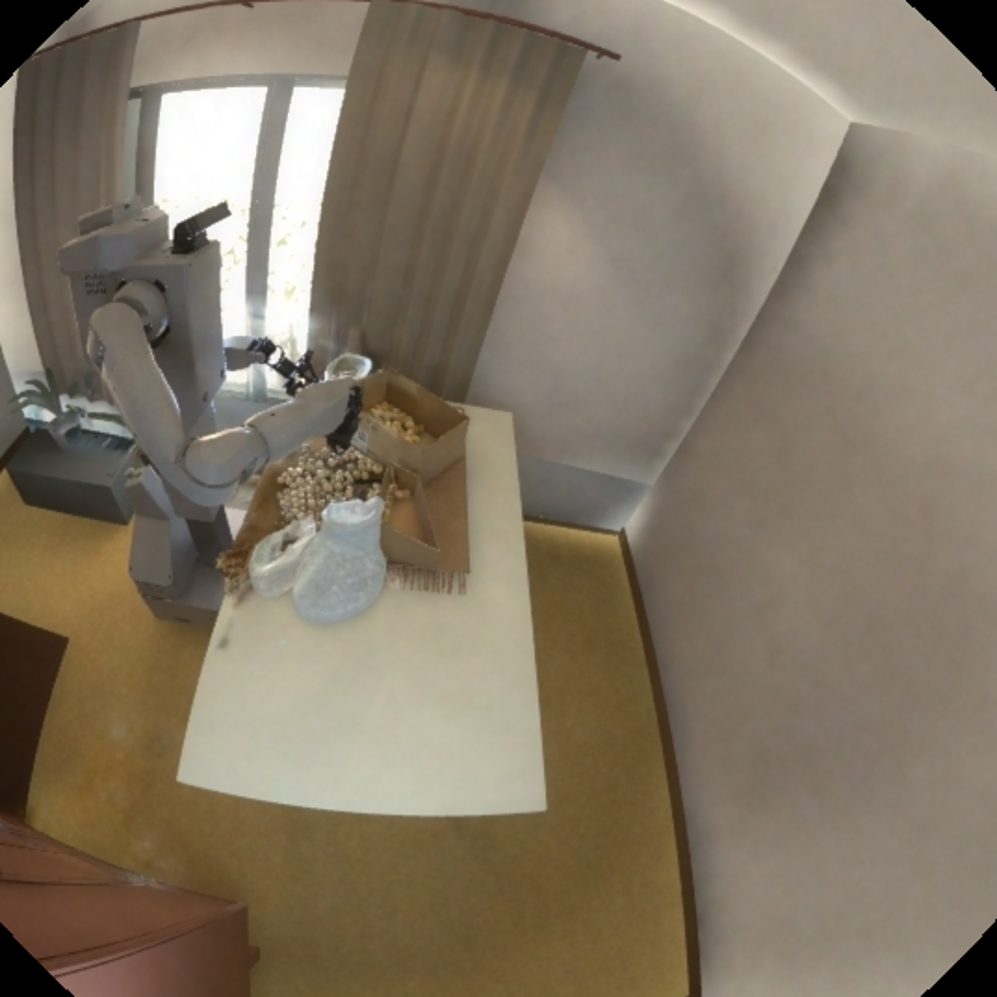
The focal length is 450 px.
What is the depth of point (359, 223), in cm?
122.0
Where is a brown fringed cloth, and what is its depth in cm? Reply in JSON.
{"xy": [442, 511], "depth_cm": 133.6}
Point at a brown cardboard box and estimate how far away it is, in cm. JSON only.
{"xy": [440, 453], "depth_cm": 136.8}
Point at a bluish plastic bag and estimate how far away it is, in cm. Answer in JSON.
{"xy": [351, 531], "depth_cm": 98.0}
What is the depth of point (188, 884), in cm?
86.3
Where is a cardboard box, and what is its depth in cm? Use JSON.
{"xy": [394, 539], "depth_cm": 112.0}
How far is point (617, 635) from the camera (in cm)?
211.4
